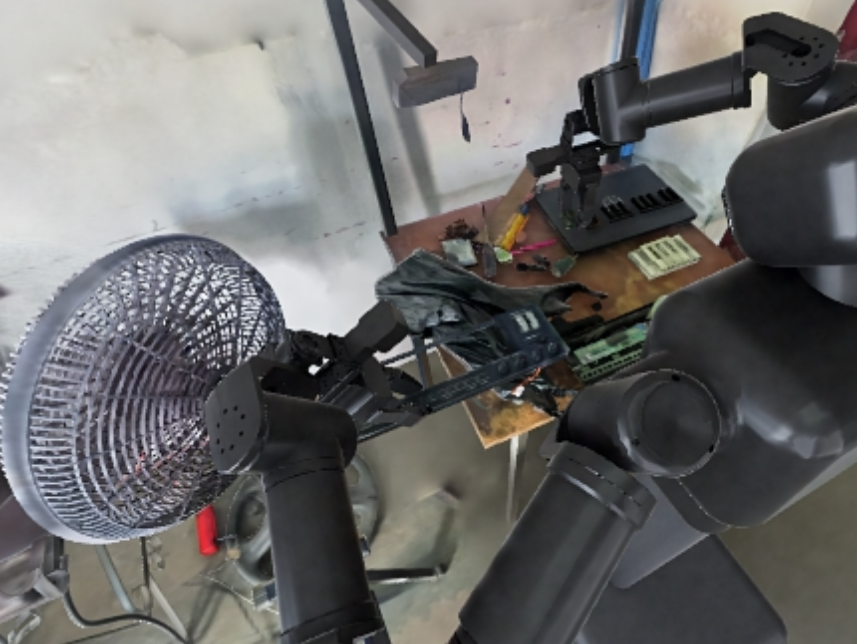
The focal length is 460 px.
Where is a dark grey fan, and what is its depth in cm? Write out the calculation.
Location: (128, 475)
Edge pixels: (82, 541), (182, 233)
Span in the image = sqrt((182 - 82)^2 + (541 - 233)^2) = 324 px
Real span: about 45.5 cm
Depth = focal length * real span / span in the image = 460 * 45.5 / 324 = 64.6 cm
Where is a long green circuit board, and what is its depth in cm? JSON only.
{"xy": [640, 329], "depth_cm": 92.9}
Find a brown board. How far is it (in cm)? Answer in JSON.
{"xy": [525, 178], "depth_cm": 125.4}
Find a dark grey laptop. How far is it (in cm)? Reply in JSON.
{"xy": [680, 214], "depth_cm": 113.3}
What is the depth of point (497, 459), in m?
1.575
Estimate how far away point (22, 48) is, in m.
0.725
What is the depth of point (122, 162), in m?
0.896
